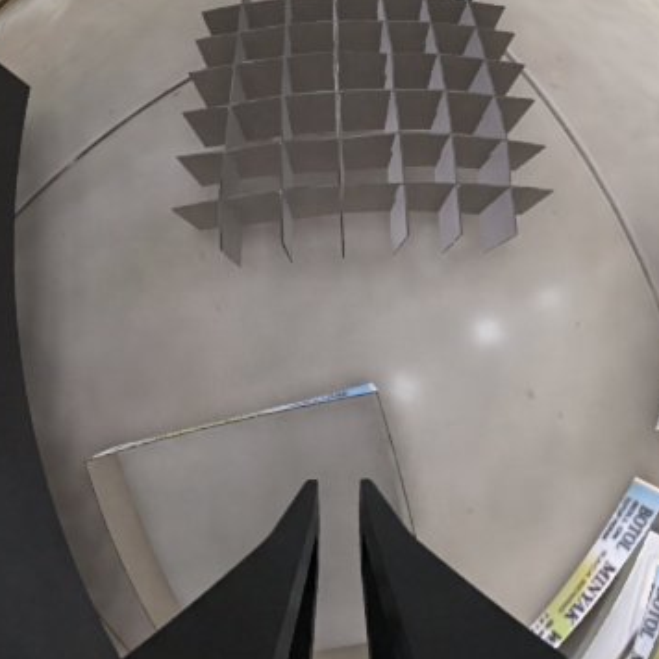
<question>How far is the point at x=415, y=82 from where the fingertips are?</question>
<answer>161mm</answer>
<question>Is the grey cardboard divider grid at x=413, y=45 positioned less than 300mm from the arm's fingertips? Reply YES or NO.</question>
<answer>YES</answer>
<question>Could you work out how far sideways the hand has to go to line up with the point at x=97, y=465?</question>
<answer>115mm left</answer>
<question>How much does the wrist need to advance for the fingertips to be even with the point at x=97, y=465?</question>
<answer>44mm</answer>
